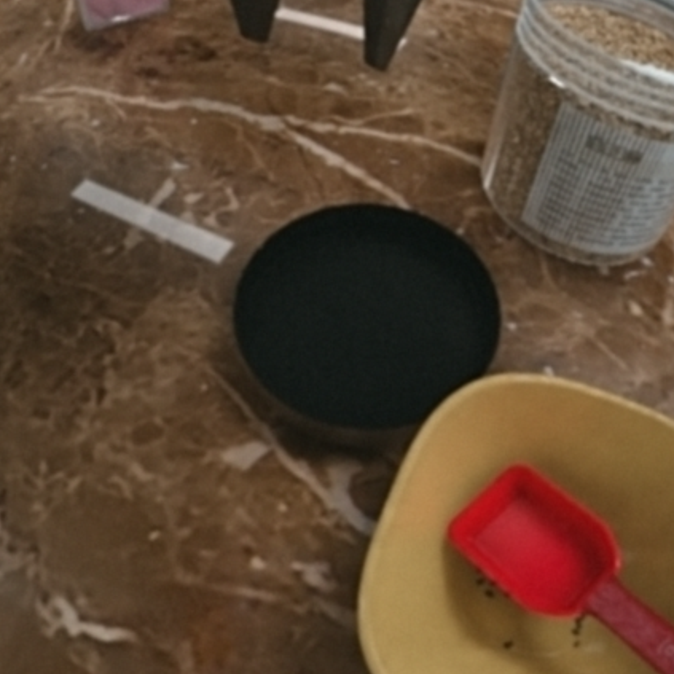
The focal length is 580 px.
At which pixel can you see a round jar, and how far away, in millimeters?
[626, 110], 149 millimeters

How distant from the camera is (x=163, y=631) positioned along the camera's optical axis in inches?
5.66

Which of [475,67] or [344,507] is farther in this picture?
[475,67]

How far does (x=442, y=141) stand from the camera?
9.68 inches

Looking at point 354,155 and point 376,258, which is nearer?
point 376,258

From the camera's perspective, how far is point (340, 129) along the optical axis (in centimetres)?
24.9

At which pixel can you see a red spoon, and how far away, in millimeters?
[556, 561], 137 millimeters

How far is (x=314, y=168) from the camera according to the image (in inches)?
9.28

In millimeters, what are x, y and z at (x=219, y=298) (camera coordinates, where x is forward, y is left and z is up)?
(201, 42, 13)

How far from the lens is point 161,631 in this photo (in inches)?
5.66

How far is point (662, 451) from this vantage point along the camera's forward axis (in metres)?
0.138

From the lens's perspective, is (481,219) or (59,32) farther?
(59,32)

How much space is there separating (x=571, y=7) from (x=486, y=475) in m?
0.179

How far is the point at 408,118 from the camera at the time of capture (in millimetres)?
254

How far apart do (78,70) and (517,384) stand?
0.292 metres

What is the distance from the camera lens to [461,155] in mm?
241

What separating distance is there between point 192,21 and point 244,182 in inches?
6.19

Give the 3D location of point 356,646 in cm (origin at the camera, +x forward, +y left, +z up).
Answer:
(14.3, -0.4, -8.5)

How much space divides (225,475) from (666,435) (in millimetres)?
127
